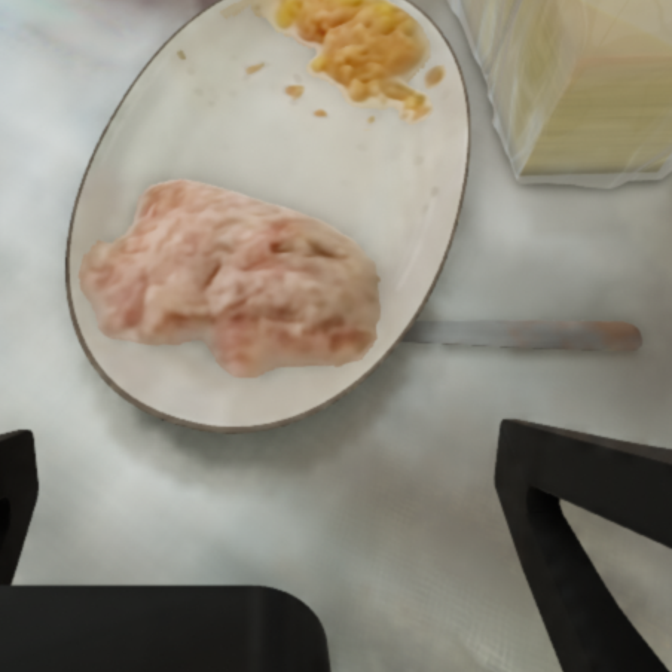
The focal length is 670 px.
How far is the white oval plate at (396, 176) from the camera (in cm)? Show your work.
Actual size ≈ 19.9 cm
Edge pixels: (108, 121), (435, 284)
Size in the image = √((435 − 108)² + (284 − 121)²) = 365 px
Distance from the camera = focal length × actual size / size in the image = 670 × 19.9 / 365 = 36.5 cm
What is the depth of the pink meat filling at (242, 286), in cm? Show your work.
Actual size ≈ 14.7 cm
Edge pixels: (96, 240), (375, 328)
Size in the image = √((375 − 96)² + (328 − 240)²) = 293 px
Distance from the camera = focal length × actual size / size in the image = 670 × 14.7 / 293 = 33.6 cm
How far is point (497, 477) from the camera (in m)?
0.129
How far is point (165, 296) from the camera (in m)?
0.321
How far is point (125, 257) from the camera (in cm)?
33.2
